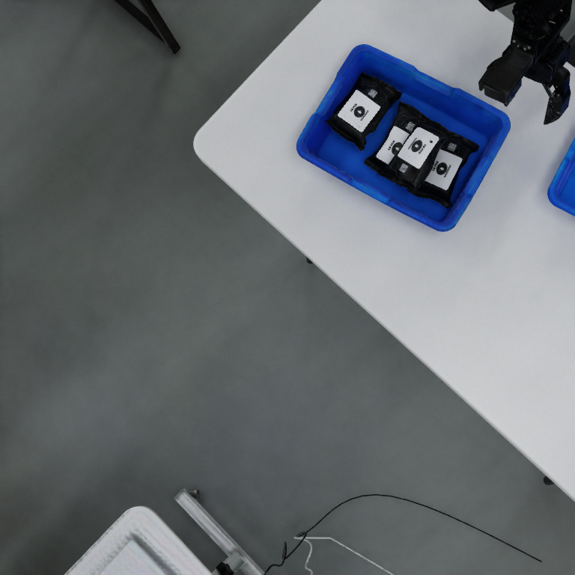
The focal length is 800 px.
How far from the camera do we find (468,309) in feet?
4.700

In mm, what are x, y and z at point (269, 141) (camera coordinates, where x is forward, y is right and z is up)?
(1528, -33, 277)

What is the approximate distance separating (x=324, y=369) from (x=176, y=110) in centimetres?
88.3

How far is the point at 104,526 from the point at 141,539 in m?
0.786

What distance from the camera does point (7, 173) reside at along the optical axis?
2426mm

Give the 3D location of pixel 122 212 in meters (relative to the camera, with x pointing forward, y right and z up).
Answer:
(2.359, -0.485, 0.221)

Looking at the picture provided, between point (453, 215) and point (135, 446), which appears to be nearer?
point (453, 215)

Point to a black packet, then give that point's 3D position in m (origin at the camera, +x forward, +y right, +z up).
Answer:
(414, 156), at (1.413, 0.223, 0.231)

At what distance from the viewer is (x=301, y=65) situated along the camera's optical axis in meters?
1.543

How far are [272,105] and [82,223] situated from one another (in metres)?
1.024

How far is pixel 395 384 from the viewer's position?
218.3cm

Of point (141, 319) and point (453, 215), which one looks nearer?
point (453, 215)

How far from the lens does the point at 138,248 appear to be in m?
2.336

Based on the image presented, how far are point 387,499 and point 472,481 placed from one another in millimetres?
230

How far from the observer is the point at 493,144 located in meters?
1.398

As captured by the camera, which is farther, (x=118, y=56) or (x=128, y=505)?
(x=118, y=56)

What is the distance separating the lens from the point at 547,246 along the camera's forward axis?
1.430m

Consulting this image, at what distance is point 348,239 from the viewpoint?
148.0 cm
